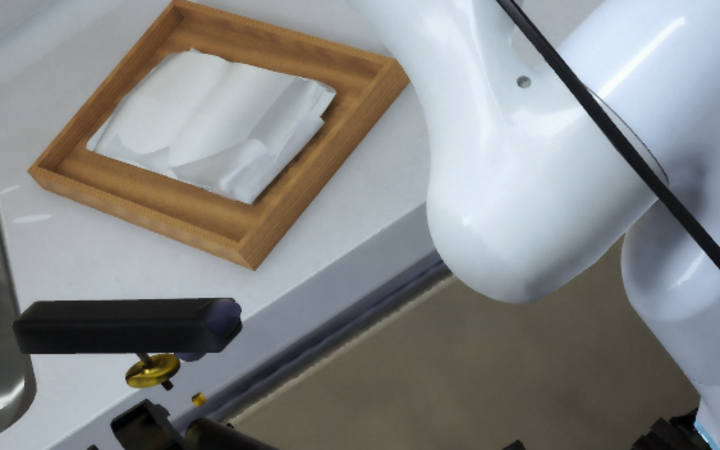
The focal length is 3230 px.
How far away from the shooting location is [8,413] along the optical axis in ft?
9.960

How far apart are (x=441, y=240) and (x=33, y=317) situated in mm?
425

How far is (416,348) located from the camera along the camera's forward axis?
2.639m

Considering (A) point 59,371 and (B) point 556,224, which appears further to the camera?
(A) point 59,371

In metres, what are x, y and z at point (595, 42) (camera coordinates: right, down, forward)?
(0.142, -0.110, 1.944)

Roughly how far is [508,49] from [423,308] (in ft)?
2.276

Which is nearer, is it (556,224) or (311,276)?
(556,224)

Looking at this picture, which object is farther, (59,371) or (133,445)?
(59,371)

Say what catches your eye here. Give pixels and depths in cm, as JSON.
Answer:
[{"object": "white paper towel", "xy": [172, 122], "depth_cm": 277.6}, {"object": "wooden tray wall", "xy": [125, 73], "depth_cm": 287.7}]

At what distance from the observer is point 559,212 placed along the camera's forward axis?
1919 millimetres

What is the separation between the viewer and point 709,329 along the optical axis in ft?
6.621

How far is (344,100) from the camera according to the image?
2.678 metres

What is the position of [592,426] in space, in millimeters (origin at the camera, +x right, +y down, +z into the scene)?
(196, 170, 2726)

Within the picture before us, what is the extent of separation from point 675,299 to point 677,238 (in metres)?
0.038

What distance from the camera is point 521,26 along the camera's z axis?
1.862m

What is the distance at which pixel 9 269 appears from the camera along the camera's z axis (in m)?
2.835

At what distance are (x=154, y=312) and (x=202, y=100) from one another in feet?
1.905

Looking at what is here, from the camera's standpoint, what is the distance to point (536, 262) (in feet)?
6.324
